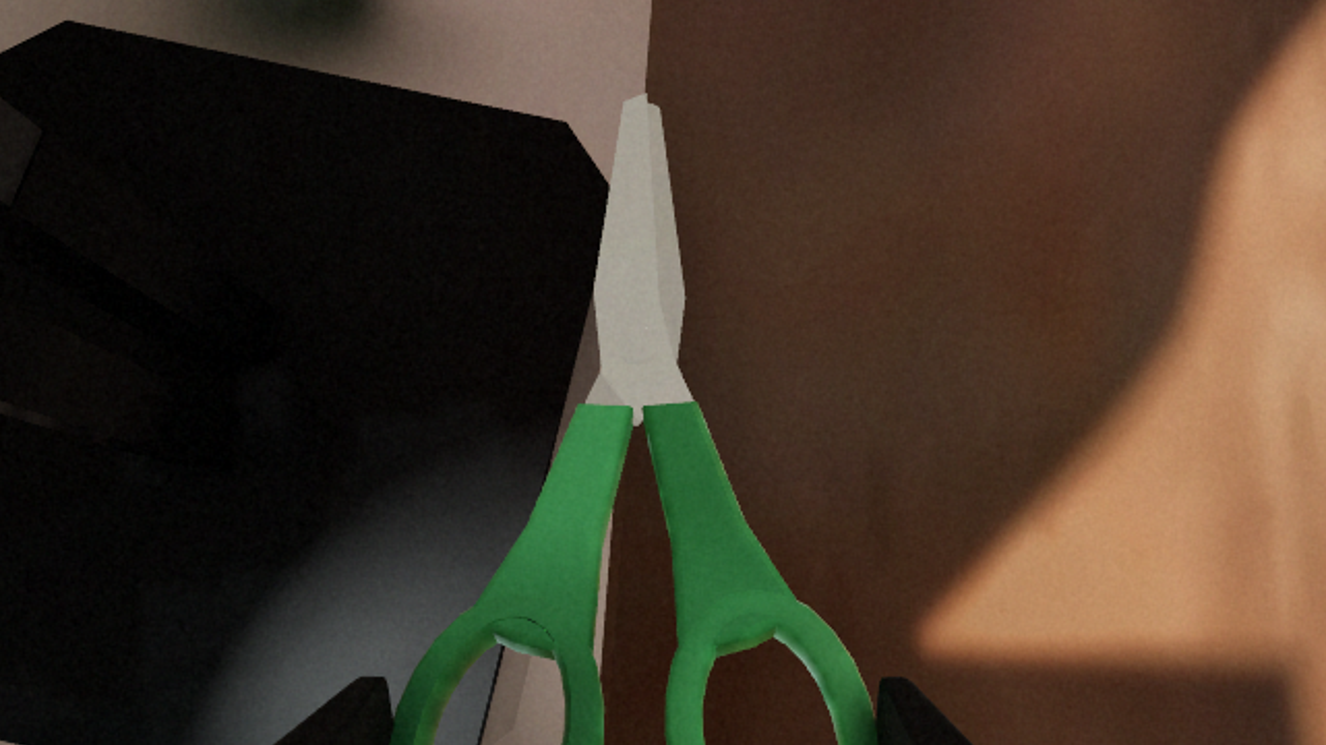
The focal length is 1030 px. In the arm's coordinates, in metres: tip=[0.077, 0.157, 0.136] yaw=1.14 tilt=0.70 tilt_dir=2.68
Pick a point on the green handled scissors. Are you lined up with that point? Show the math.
Green handled scissors: at (634, 263)
Where the gripper would land, going straight down: (644, 685)
Offset right in the picture ≈ -0.002 m
Offset up in the picture ≈ 0.061 m
Picture right, in the arm's axes = (cos(yaw), sin(yaw)) = (cos(1.14), sin(1.14)) = (0.418, 0.909)
Picture up, in the arm's axes = (-sin(yaw), cos(yaw)) = (-0.909, 0.418)
Move = offset right · picture right + offset up · picture up = -0.002 · (0.418, 0.909) + 0.061 · (-0.909, 0.418) = (-0.056, 0.024) m
New position = tip + move = (0.077, 0.157) + (-0.056, 0.024) = (0.021, 0.181) m
Length of the move = √((-0.056)² + 0.024²) = 0.061 m
Lined up (within 0.02 m)? 0.061 ≥ 0.02, so no
